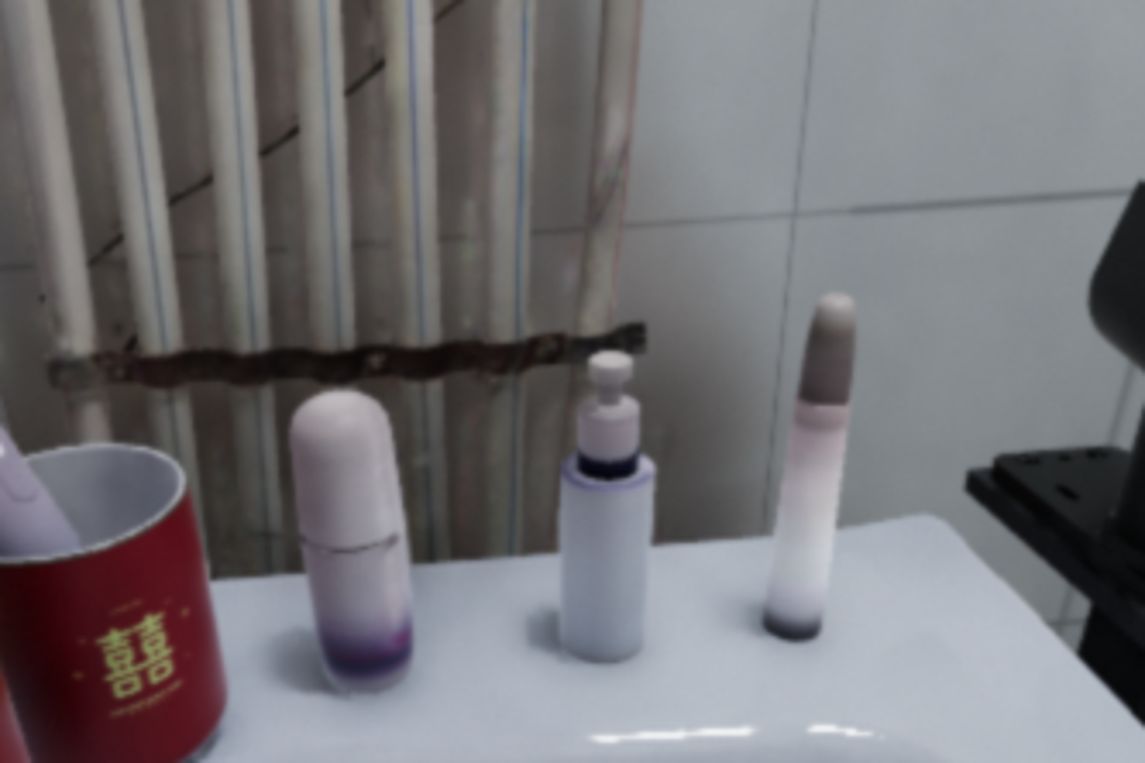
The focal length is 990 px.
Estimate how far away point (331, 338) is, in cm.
55.2
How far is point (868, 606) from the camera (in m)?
0.433
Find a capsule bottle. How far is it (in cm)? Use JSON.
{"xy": [379, 599], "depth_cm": 37.3}
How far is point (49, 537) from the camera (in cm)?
33.7
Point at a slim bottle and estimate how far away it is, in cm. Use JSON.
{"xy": [813, 438], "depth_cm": 37.0}
